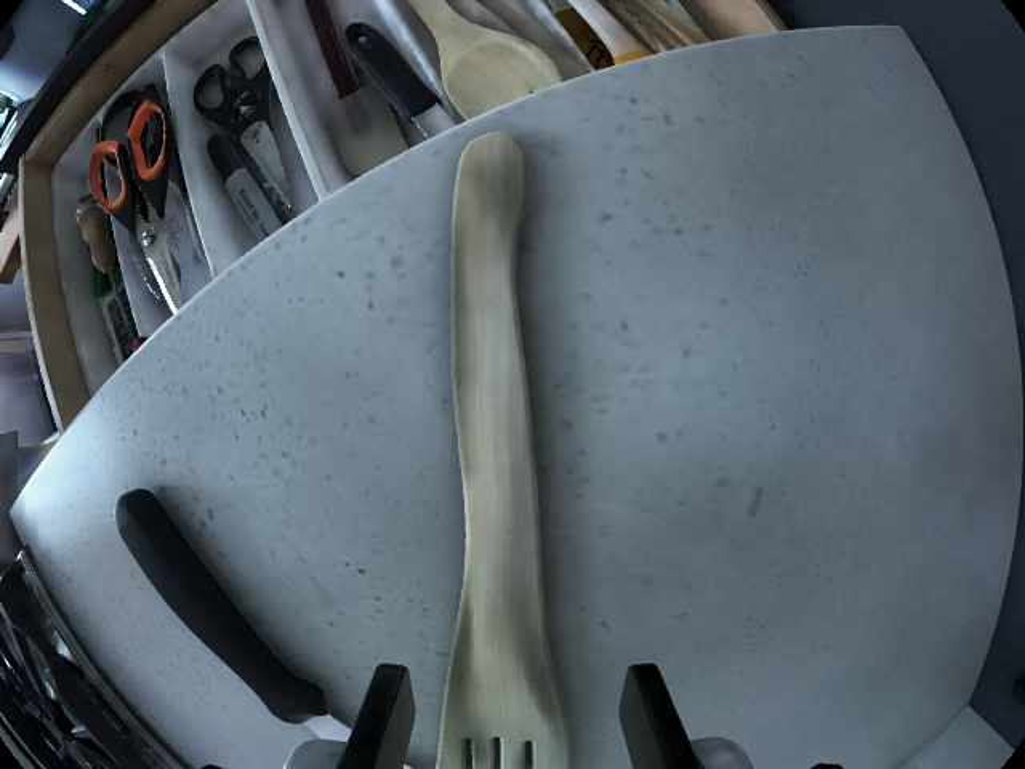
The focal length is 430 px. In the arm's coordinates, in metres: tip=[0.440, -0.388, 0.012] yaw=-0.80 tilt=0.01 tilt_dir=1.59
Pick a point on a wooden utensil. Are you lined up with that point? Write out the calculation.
Wooden utensil: at (508, 683)
Where the gripper would land: (517, 597)
Gap right in the image ≈ -0.004 m
Gap up in the image ≈ -0.044 m
Image right, in the arm's axes = (cos(yaw), sin(yaw)) = (cos(-0.80), sin(-0.80)) = (0.697, -0.717)
Image up, in the arm's axes = (-sin(yaw), cos(yaw)) = (0.717, 0.697)
Move = gap right × image right + gap up × image up = -0.004 × (0.697, -0.717) + (-0.044) × (0.717, 0.697) = (-0.034, -0.028) m
Goal = tip + move = (0.440, -0.388) + (-0.034, -0.028) = (0.406, -0.416) m
Length of the move = √((-0.034)² + (-0.028)²) = 0.044 m
Lined up (within 0.02 m)? 0.044 ≥ 0.02, so no
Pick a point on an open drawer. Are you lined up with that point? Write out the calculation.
Open drawer: at (72, 390)
Where the gripper would land: (517, 597)
Gap right in the image ≈ -0.378 m
Gap up in the image ≈ 0.056 m
Image right, in the arm's axes = (cos(yaw), sin(yaw)) = (cos(-0.80), sin(-0.80)) = (0.697, -0.717)
Image up, in the arm's axes = (-sin(yaw), cos(yaw)) = (0.717, 0.697)
Move = gap right × image right + gap up × image up = -0.378 × (0.697, -0.717) + 0.056 × (0.717, 0.697) = (-0.223, 0.310) m
Goal = tip + move = (0.440, -0.388) + (-0.223, 0.310) = (0.217, -0.078) m
Length of the move = √((-0.223)² + 0.310²) = 0.382 m
Lined up (within 0.02 m)? 0.382 ≥ 0.02, so no
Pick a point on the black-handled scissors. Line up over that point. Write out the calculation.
Black-handled scissors: at (258, 130)
Where the gripper would land: (517, 597)
Gap right in the image ≈ -0.195 m
Gap up in the image ≈ 0.250 m
Image right, in the arm's axes = (cos(yaw), sin(yaw)) = (cos(-0.80), sin(-0.80)) = (0.697, -0.717)
Image up, in the arm's axes = (-sin(yaw), cos(yaw)) = (0.717, 0.697)
Move = gap right × image right + gap up × image up = -0.195 × (0.697, -0.717) + 0.250 × (0.717, 0.697) = (0.043, 0.314) m
Goal = tip + move = (0.440, -0.388) + (0.043, 0.314) = (0.483, -0.074) m
Length of the move = √(0.043² + 0.314²) = 0.317 m
Lined up already (within 0.02 m)? 0.317 ≥ 0.02, so no
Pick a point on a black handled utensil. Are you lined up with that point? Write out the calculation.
Black handled utensil: at (414, 112)
Where the gripper would land: (517, 597)
Gap right in the image ≈ -0.062 m
Gap up in the image ≈ 0.225 m
Image right, in the arm's axes = (cos(yaw), sin(yaw)) = (cos(-0.80), sin(-0.80)) = (0.697, -0.717)
Image up, in the arm's axes = (-sin(yaw), cos(yaw)) = (0.717, 0.697)
Move = gap right × image right + gap up × image up = -0.062 × (0.697, -0.717) + 0.225 × (0.717, 0.697) = (0.118, 0.201) m
Goal = tip + move = (0.440, -0.388) + (0.118, 0.201) = (0.558, -0.187) m
Length of the move = √(0.118² + 0.201²) = 0.233 m
Lined up (within 0.02 m)? 0.233 ≥ 0.02, so no
